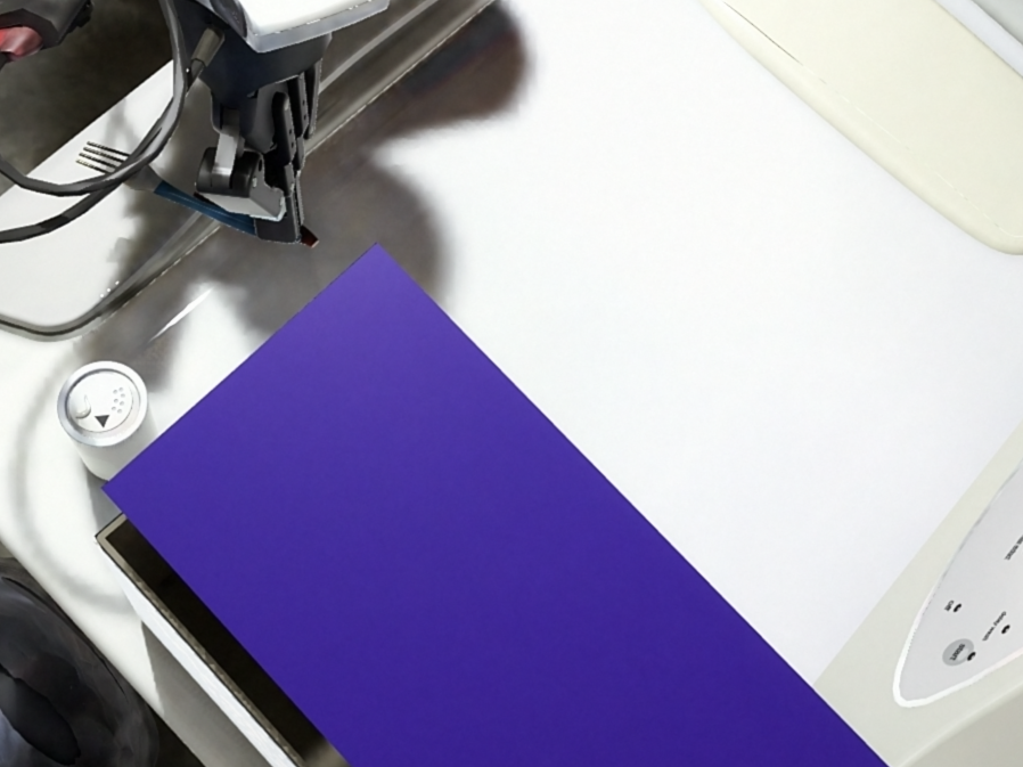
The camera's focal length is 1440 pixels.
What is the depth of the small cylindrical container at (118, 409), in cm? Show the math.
True size: about 4.1 cm
Edge pixels: (70, 439), (146, 392)
Size in the image = sqrt((146 - 70)^2 + (439 - 392)^2) = 89 px
Depth = focal length * true size / size in the image = 1440 * 4.1 / 89 = 66.3 cm
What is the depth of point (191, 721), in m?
0.731
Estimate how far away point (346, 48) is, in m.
0.917
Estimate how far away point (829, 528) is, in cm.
83.0
